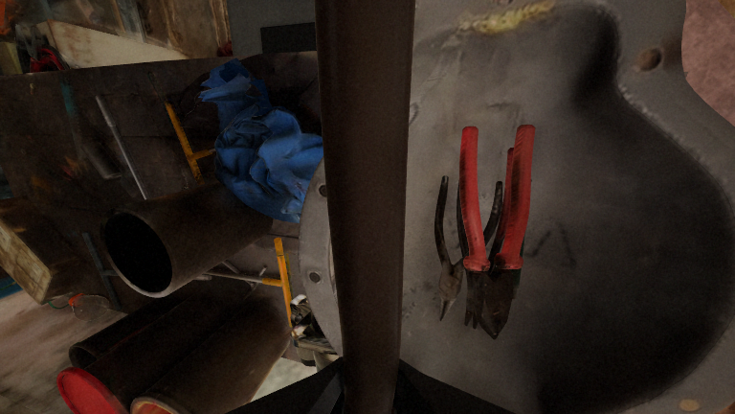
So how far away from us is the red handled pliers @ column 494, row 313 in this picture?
Around 0.225 metres

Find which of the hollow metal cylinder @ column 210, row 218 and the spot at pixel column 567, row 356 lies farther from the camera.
The hollow metal cylinder @ column 210, row 218

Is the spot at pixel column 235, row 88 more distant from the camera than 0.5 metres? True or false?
False

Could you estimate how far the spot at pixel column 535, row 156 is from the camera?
Around 0.195 metres

